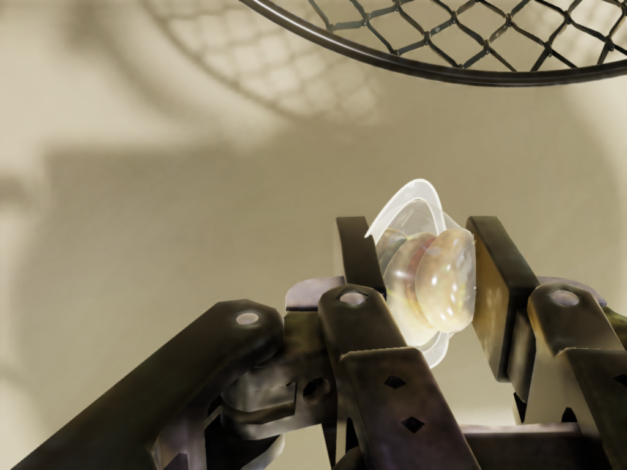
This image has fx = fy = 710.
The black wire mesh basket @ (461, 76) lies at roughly 13 centimetres from the camera.
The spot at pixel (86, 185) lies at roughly 26 centimetres from the camera.
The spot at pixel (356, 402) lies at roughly 9 centimetres from the camera.
